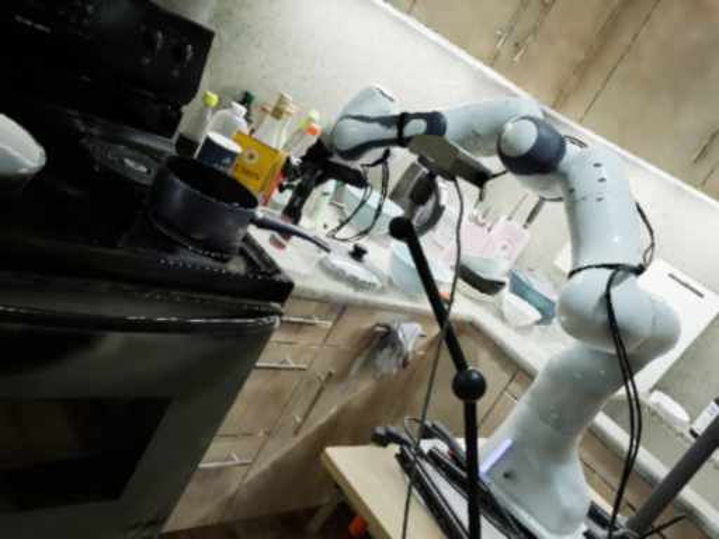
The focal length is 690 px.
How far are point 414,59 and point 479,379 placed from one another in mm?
1476

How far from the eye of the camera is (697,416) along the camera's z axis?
2.09 meters

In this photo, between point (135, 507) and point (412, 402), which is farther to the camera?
point (412, 402)

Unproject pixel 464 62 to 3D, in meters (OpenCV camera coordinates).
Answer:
(0.338, -0.669, 2.222)

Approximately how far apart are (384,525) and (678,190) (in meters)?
1.72

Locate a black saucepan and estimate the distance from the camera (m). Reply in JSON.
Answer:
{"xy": [183, 204], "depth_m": 1.161}

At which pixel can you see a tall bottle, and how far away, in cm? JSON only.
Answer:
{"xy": [264, 135], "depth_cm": 165.7}

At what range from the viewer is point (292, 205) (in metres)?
1.52

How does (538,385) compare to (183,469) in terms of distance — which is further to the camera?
(183,469)

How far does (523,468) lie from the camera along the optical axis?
1.09 m

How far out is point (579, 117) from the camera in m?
2.13

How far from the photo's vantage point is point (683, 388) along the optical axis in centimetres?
212.5

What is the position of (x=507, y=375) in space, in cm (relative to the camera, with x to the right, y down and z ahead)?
(40.1, 28.7, 186.3)

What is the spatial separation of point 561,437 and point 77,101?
1.15 m

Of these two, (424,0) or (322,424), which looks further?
(322,424)

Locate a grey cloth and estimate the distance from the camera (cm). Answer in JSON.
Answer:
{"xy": [385, 361], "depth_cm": 174.5}

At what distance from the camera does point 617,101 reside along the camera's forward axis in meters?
2.06

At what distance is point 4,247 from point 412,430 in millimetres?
1406

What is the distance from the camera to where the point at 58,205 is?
107.2 cm

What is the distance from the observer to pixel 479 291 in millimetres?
2043
